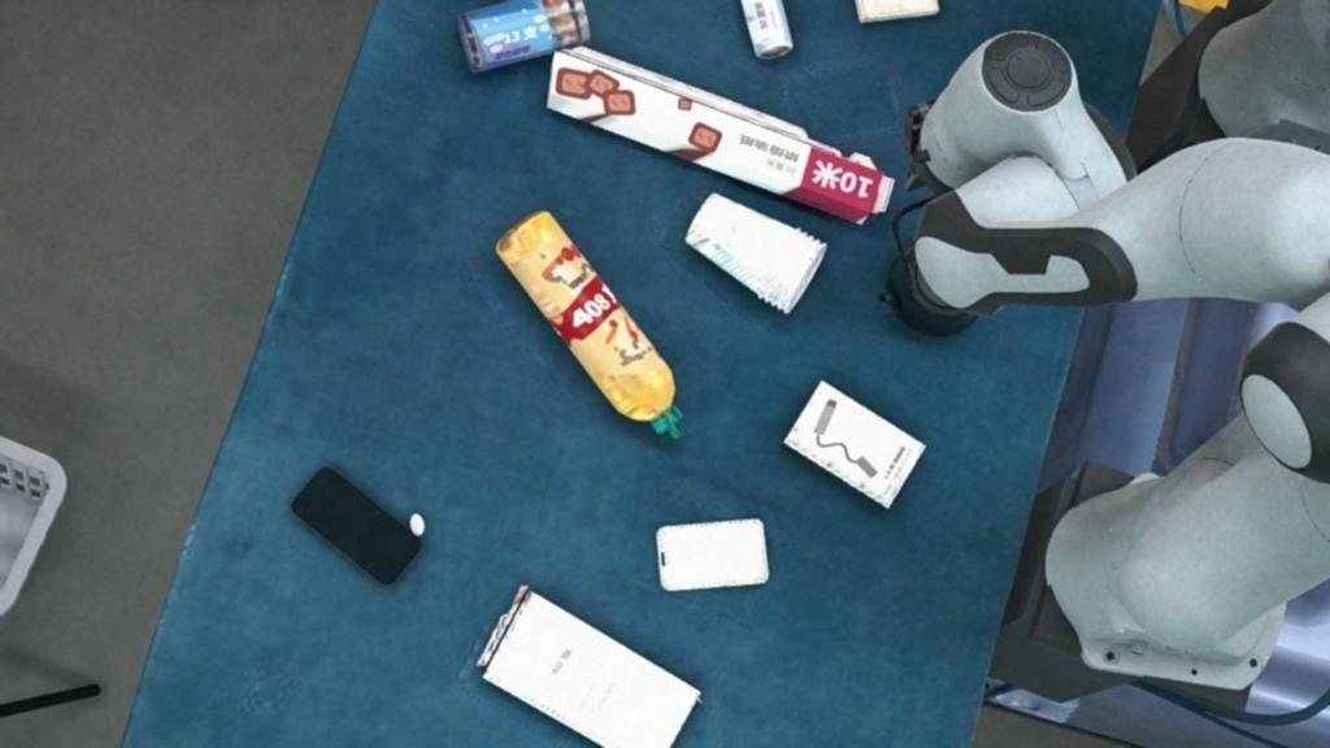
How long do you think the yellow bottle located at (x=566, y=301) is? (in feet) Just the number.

0.7

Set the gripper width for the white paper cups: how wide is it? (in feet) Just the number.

0.2

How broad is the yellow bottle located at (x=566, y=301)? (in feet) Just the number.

0.2

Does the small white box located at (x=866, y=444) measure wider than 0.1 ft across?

yes

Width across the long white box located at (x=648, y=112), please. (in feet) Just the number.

0.2

